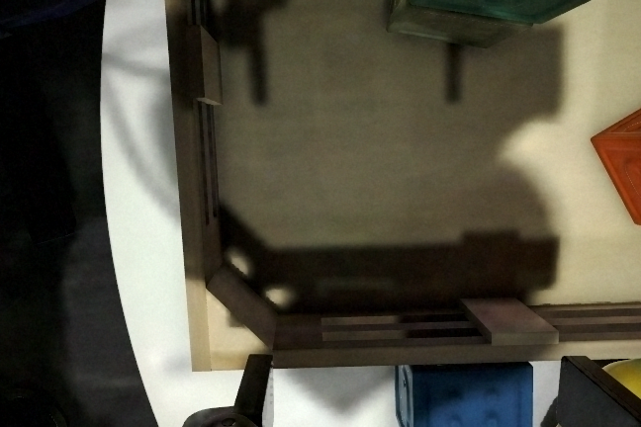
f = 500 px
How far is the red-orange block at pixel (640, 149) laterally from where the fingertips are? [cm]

11.5 centimeters right

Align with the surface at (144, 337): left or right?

left

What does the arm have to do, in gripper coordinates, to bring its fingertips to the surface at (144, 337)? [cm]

12.5 centimeters left, 3.8 centimeters down, 11.3 centimeters forward

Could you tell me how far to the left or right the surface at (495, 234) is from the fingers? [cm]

6.6 centimeters right

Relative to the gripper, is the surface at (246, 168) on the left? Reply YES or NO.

YES

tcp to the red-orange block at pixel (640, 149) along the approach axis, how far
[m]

0.075 meters

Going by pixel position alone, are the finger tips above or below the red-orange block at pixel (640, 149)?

below

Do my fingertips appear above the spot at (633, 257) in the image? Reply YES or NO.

NO

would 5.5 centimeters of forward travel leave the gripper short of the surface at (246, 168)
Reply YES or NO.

YES

